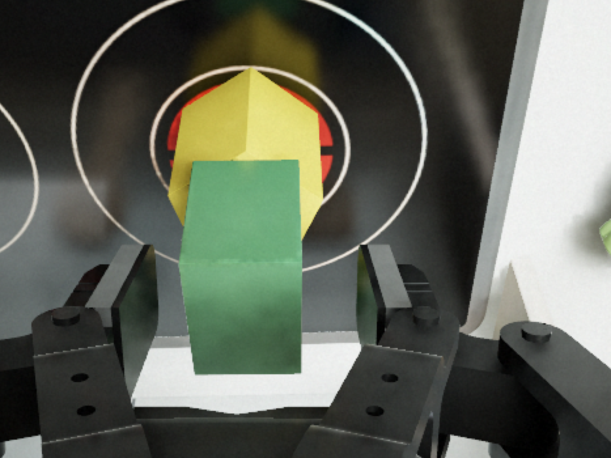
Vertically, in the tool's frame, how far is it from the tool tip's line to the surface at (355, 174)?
0.7 cm up
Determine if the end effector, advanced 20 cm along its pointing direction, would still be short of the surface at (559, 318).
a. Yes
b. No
b
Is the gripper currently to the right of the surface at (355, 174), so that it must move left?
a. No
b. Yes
a
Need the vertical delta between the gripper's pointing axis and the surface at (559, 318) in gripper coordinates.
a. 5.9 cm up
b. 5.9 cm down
b
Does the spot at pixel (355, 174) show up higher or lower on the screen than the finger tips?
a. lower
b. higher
b
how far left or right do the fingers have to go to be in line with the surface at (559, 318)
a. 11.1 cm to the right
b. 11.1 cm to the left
a
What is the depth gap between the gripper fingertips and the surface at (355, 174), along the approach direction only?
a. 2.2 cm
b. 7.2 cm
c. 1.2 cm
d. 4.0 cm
b
